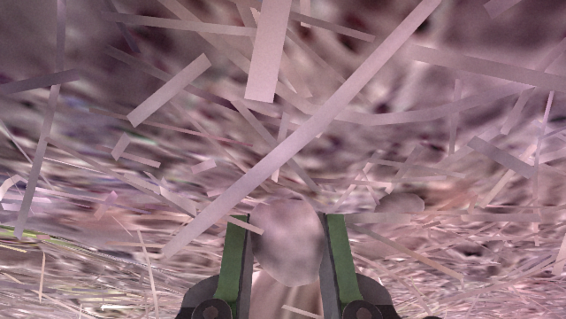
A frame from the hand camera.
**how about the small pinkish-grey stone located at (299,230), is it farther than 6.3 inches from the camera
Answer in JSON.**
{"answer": false}

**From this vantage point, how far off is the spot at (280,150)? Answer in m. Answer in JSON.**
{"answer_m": 0.067}

